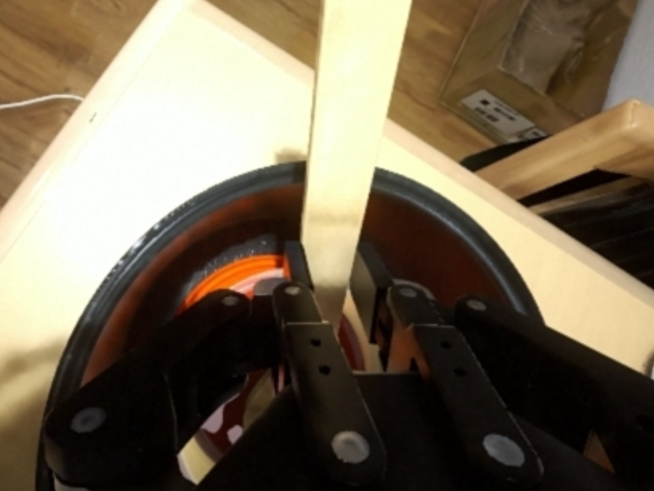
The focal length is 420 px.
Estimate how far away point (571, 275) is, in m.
0.40
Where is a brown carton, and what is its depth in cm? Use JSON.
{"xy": [515, 58], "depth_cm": 120.8}
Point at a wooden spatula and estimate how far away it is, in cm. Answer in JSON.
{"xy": [374, 32], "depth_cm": 12.3}
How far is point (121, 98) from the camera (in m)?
0.33
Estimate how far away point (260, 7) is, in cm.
124.5
